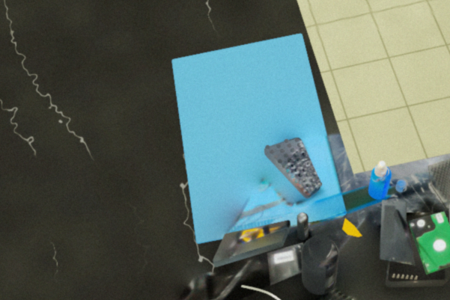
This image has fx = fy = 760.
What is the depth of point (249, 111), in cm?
162.2
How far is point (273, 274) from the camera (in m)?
1.44
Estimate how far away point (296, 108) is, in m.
1.61
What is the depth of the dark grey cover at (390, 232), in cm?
138.4
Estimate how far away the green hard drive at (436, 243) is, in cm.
139.8
